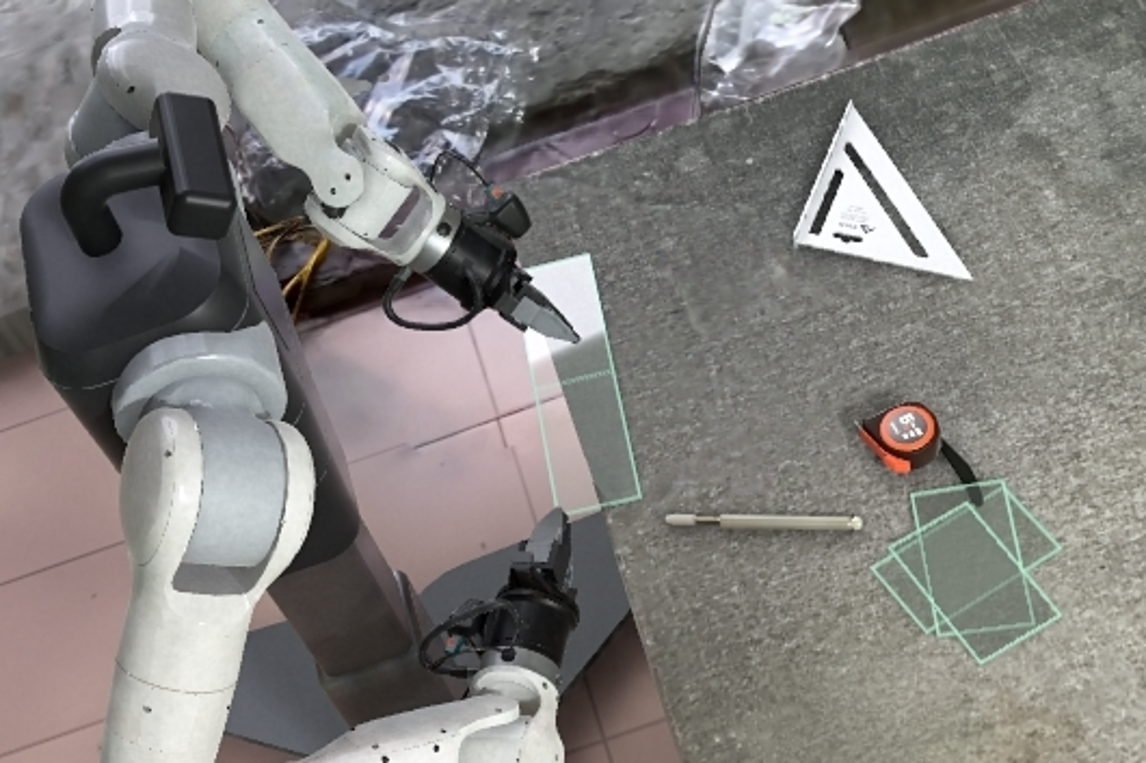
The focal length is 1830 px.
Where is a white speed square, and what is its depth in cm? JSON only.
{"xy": [857, 204], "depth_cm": 192.8}
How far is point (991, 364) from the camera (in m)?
1.81
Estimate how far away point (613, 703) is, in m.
2.56
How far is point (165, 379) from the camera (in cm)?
136.8
